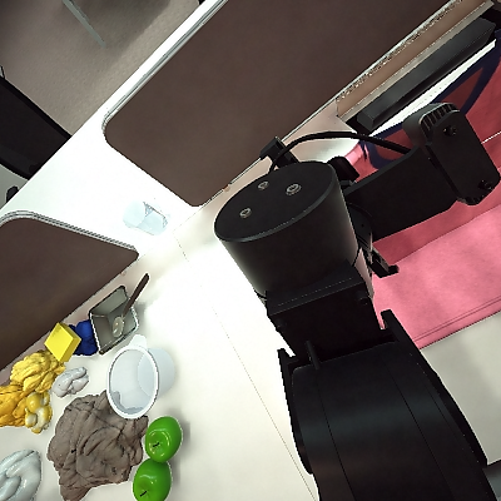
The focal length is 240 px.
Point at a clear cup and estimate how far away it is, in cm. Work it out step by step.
Position in the image: (147, 213)
Endpoints: (125, 209), (167, 223)
Size in the image = sqrt((167 - 125)**2 + (223 - 209)**2) = 44 px
Actual size ~ 11.6 cm
Depth = focal length * actual size / size in the image = 240 * 11.6 / 44 = 63.3 cm
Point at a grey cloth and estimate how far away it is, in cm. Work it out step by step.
Position in the image: (102, 456)
Endpoints: (49, 460), (148, 419)
Size in the image = sqrt((148 - 49)**2 + (460 - 419)**2) = 107 px
Actual size ~ 27.4 cm
Depth = focal length * actual size / size in the image = 240 * 27.4 / 107 = 61.5 cm
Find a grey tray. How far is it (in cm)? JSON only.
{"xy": [108, 307], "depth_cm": 71.3}
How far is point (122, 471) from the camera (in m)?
0.57
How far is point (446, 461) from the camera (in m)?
0.07
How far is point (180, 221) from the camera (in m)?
0.70
